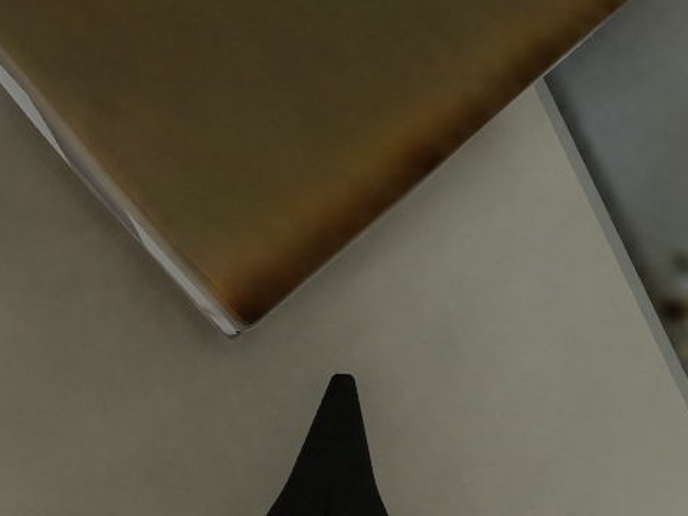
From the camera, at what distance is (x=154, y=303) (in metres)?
0.170

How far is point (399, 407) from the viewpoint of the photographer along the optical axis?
0.182 metres

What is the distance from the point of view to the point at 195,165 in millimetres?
96

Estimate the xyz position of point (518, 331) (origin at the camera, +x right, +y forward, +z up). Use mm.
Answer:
(68, 199, -29)

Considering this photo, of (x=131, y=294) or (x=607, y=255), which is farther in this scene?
(x=607, y=255)

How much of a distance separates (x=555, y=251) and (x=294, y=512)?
16.2 cm

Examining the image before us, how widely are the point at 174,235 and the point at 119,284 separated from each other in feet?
0.285

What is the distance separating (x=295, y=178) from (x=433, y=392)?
4.52 inches

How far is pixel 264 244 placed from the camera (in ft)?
0.316

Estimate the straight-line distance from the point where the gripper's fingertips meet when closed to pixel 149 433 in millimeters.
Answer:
74

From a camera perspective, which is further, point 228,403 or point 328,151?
point 228,403

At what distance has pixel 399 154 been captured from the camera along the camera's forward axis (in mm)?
106

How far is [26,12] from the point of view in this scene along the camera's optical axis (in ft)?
0.307

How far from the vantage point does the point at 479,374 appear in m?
0.192

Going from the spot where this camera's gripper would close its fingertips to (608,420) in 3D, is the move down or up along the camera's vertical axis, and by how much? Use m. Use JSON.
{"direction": "down", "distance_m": 0.034}

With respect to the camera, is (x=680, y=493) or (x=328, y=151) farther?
(x=680, y=493)

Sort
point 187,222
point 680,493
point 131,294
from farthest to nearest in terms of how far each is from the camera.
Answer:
point 680,493
point 131,294
point 187,222

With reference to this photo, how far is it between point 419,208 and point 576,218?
0.235 ft

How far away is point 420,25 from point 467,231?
0.102 m

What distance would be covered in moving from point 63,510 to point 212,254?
0.362 ft

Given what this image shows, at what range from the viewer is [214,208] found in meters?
0.095

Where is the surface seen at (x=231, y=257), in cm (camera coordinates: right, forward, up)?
(-2.0, 9.4, 0.0)

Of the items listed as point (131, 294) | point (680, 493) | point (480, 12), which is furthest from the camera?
point (680, 493)

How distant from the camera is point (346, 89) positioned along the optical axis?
106 mm

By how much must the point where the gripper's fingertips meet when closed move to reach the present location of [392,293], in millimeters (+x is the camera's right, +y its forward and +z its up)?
(17, 65, 18)

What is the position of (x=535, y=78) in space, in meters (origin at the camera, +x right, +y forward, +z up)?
(0.045, 0.119, 0.042)

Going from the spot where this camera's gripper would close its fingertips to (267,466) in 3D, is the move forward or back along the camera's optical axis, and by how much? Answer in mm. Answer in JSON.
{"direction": "forward", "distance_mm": 44}
